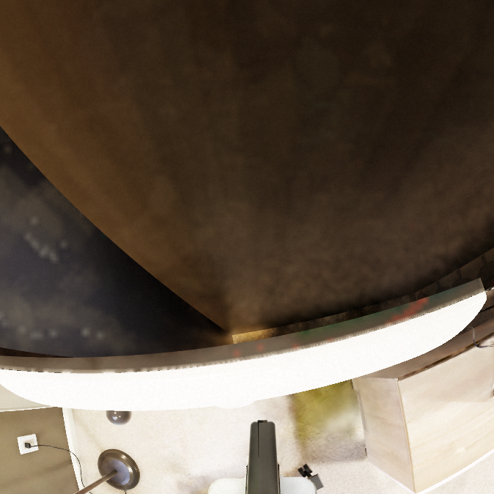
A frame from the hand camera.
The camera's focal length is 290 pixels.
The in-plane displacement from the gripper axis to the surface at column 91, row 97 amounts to 7.9 cm left and 14.0 cm up.
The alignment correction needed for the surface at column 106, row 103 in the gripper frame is 7.3 cm left and 13.7 cm up.
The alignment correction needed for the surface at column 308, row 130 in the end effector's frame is 2.7 cm right and 12.6 cm up.
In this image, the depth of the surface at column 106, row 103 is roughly 11.2 cm.
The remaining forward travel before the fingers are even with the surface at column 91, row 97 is 4.1 cm.
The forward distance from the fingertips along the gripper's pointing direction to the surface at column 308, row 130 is 9.1 cm.
